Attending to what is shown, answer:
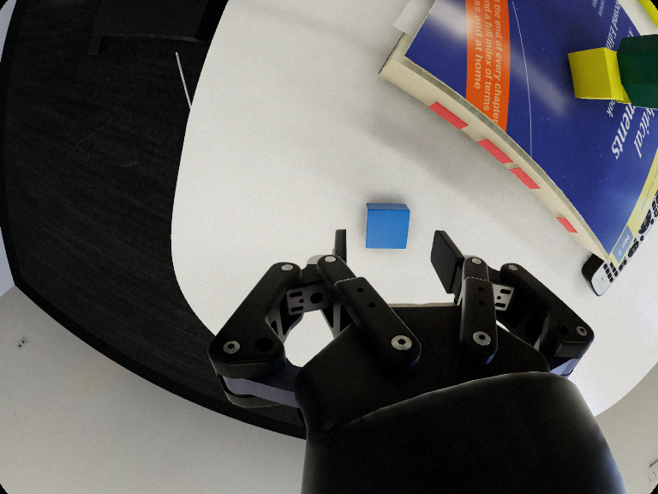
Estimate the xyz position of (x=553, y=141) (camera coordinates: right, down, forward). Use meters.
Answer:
(0.126, -0.059, 0.113)

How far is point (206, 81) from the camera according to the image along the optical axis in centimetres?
15.8

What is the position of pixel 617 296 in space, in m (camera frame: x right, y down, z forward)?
(0.384, 0.066, 0.225)

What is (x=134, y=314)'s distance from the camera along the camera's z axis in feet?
4.36

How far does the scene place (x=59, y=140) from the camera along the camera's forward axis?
86.7 cm

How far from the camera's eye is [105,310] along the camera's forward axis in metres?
1.35

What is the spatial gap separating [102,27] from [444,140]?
1.14 meters

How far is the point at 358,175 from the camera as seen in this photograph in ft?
0.61

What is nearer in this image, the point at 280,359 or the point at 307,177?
the point at 280,359

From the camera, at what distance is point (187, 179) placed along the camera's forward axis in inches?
7.52

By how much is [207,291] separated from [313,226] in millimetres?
119

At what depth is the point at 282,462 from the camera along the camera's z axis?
4.741 ft

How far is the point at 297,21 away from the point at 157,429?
199.9cm

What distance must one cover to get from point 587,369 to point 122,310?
197.3 cm

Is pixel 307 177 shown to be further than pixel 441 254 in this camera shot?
Yes

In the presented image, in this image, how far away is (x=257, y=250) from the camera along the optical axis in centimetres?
21.6

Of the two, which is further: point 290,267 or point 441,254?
point 441,254
